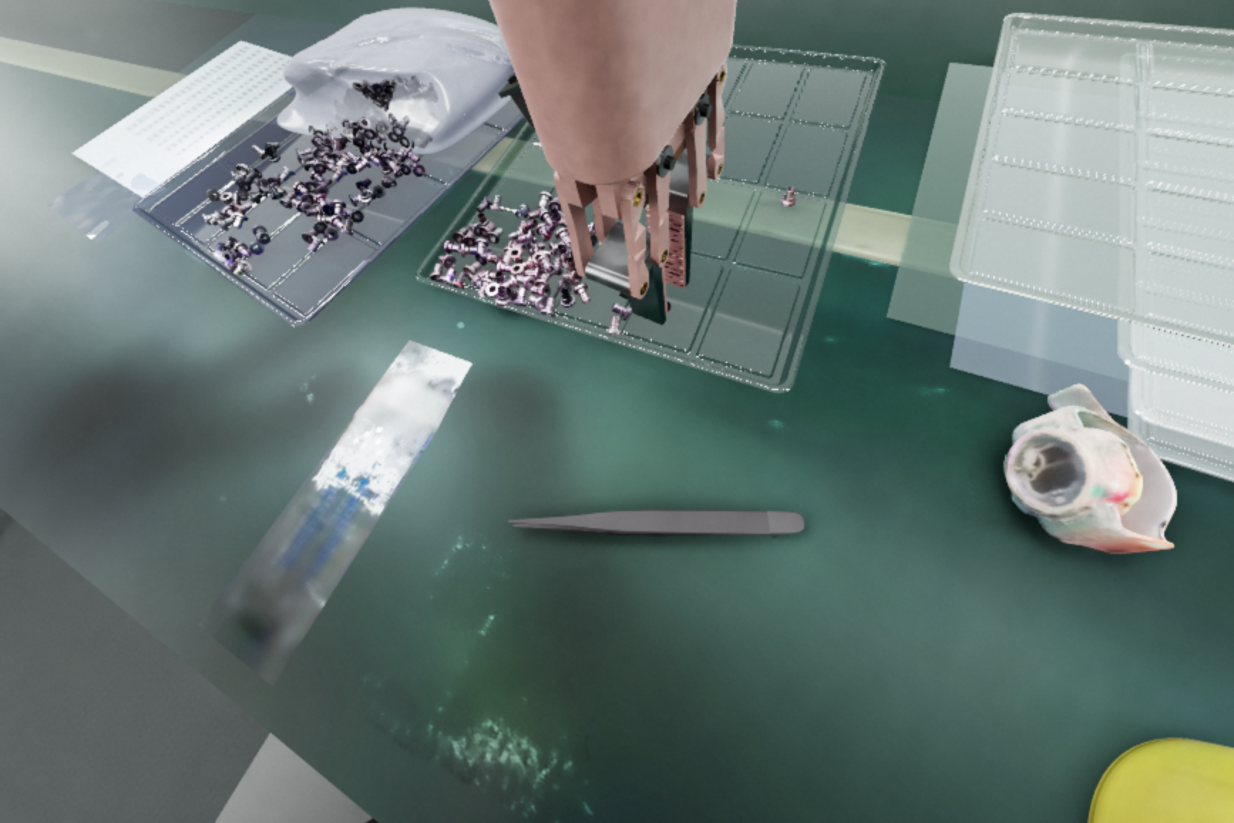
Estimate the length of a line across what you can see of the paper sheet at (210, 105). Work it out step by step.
Real span: about 20.9 cm
Opposite edges: (107, 175), (286, 55)
Span in the image = sqrt((286 - 107)^2 + (175 - 55)^2) = 216 px
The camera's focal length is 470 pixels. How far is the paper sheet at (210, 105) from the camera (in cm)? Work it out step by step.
Depth = focal length * real span / span in the image = 470 * 20.9 / 216 = 45.5 cm
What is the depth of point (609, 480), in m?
0.243
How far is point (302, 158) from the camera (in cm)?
39.9
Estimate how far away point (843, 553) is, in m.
0.212
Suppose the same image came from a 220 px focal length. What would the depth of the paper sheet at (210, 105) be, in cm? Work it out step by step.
Depth = focal length * real span / span in the image = 220 * 20.9 / 216 = 21.3 cm
